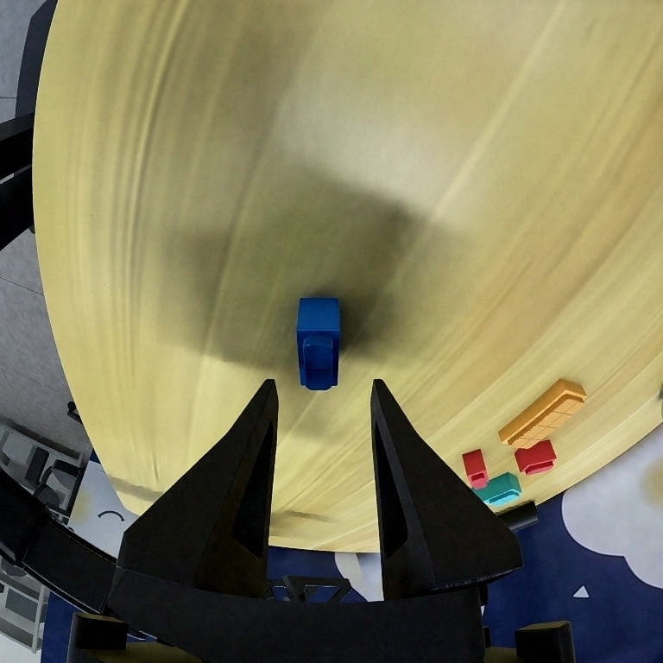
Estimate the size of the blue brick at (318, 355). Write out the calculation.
Physical span ≈ 3.6 cm
Endpoints: (318, 298), (318, 389)
Span in the image = 389 − 298 = 91 px
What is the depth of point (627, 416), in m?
0.220
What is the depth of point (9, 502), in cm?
18.5
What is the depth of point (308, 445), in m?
0.209
